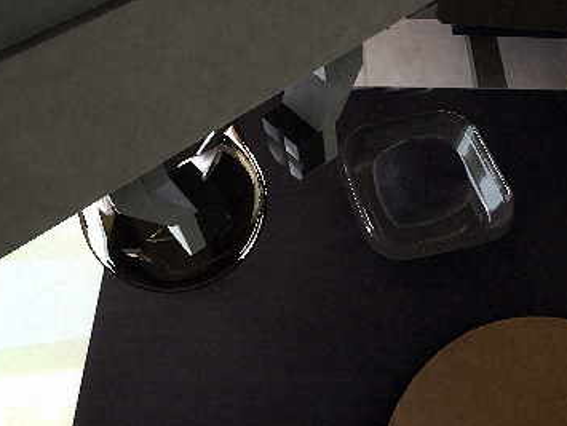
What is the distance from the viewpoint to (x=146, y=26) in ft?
0.330

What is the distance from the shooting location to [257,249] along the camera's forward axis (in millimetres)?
330

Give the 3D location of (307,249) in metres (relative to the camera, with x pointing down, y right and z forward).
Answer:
(0.020, 0.014, 0.329)

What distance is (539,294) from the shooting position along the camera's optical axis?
0.313 m

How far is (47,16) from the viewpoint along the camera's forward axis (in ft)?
0.303

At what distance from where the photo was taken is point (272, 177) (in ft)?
1.148

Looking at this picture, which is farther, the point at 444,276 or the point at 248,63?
the point at 444,276

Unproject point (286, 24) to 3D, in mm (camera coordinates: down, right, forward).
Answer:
(-41, 1, 120)

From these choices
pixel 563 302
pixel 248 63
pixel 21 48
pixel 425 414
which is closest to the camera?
pixel 21 48

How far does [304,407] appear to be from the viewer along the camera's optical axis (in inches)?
11.50

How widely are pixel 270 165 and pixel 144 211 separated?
0.711 feet

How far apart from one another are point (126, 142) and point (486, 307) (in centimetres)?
25.1

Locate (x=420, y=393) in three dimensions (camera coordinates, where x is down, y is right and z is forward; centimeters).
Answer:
(8.7, 6.7, 28.3)

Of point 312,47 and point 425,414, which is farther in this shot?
point 425,414

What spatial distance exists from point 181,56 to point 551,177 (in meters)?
0.302

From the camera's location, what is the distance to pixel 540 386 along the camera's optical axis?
282 mm

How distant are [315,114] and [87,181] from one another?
73mm

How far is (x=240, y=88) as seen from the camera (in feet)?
0.402

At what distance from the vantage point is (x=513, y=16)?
0.557m

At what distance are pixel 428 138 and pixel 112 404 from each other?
0.208 metres

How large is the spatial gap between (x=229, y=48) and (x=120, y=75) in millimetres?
23

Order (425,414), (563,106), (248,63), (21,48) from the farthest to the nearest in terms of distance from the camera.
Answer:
1. (563,106)
2. (425,414)
3. (248,63)
4. (21,48)
